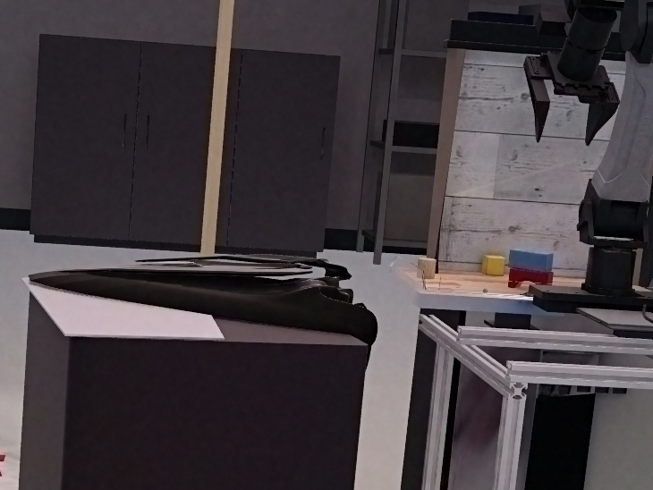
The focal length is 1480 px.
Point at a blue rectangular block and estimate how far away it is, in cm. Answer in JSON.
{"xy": [521, 256], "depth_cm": 224.5}
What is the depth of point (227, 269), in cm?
218.9
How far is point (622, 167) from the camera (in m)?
1.927
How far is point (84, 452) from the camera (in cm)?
193.5
